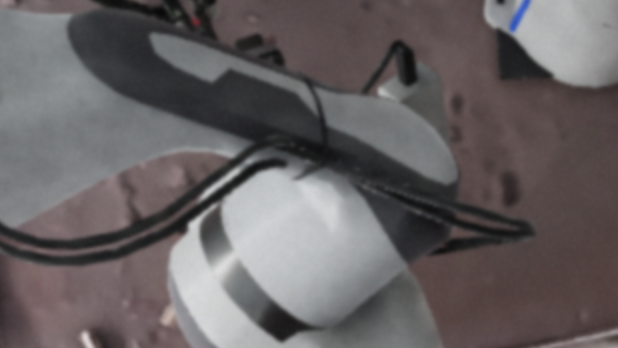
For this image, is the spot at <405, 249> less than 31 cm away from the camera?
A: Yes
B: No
B
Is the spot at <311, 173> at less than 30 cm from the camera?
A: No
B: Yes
A
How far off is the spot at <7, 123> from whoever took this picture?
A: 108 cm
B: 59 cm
B
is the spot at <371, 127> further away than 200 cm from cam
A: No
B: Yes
A
